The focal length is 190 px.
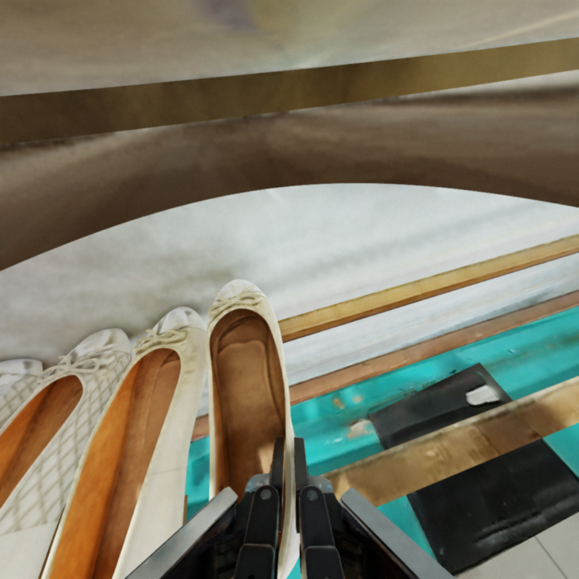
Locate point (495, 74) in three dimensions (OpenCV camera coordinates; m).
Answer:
(0.160, -0.168, 0.150)

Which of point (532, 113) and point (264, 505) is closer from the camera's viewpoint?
point (532, 113)

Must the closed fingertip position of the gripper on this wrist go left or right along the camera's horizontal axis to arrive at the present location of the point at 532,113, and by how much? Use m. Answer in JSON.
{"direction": "right", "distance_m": 0.041}

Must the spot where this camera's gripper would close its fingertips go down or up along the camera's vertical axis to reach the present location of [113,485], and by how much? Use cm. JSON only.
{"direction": "down", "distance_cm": 5.2}

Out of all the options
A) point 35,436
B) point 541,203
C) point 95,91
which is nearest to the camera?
point 95,91

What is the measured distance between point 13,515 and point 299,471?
208mm

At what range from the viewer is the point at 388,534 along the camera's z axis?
72 mm

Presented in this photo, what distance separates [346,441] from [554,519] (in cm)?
42.2

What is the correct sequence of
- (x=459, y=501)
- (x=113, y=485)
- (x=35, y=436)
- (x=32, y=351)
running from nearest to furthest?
(x=113, y=485) → (x=35, y=436) → (x=32, y=351) → (x=459, y=501)

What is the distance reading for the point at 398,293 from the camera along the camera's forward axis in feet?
0.929

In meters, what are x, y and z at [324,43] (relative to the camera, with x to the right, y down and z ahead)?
(0.013, -0.087, 0.068)

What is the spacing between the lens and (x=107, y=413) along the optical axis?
0.177 m

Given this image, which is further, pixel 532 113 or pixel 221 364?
pixel 221 364

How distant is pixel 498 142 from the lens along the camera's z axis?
20mm

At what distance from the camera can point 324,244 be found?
11.41 inches

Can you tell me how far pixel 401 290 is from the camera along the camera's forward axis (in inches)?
11.27

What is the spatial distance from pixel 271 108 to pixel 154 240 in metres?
0.173

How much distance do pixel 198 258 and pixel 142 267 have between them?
0.202 ft

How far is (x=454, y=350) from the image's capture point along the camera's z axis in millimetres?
641

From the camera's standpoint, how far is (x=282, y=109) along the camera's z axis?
132mm

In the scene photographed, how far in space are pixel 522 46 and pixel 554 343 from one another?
92.3cm

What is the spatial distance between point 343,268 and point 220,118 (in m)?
0.263

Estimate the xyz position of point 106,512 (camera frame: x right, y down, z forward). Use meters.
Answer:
(-0.142, 0.173, 0.149)

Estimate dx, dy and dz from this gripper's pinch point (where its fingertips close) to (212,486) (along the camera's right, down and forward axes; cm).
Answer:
(-4.6, 0.6, -1.7)

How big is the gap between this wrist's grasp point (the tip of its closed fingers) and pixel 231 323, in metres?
0.139

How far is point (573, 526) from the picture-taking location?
745 millimetres
